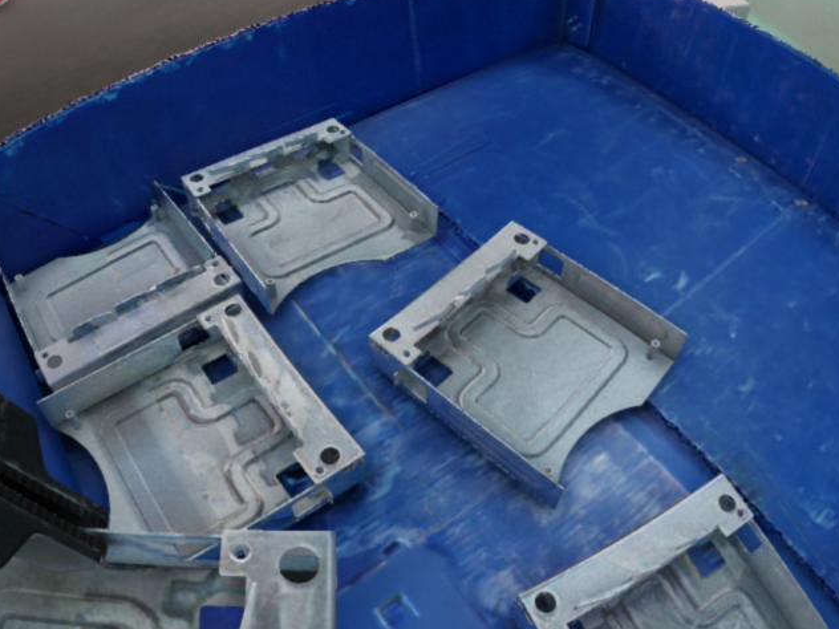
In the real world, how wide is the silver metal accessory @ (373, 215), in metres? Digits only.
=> 0.114
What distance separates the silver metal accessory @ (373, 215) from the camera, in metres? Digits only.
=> 0.394
